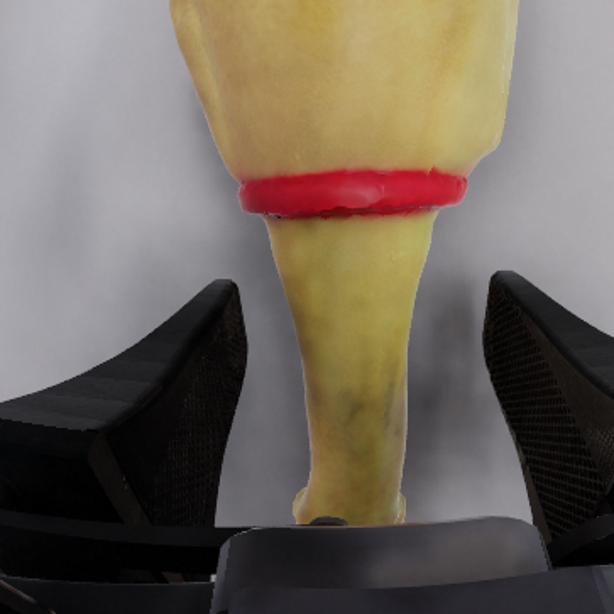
Query: what depth is the spot at pixel (191, 127) at
Round it.
Result: Looks like 0.17 meters.
Query: In terms of depth, which comes first from the camera: the spot at pixel (54, 318) or the spot at pixel (518, 293)?
Result: The closer one is the spot at pixel (518, 293).
Query: nearer the camera? the spot at pixel (438, 200) or the spot at pixel (241, 335)
Result: That's the spot at pixel (438, 200).
Query: Which one is more in the foreground, the spot at pixel (32, 235) or the spot at pixel (134, 269)?
Result: The closer one is the spot at pixel (134, 269).
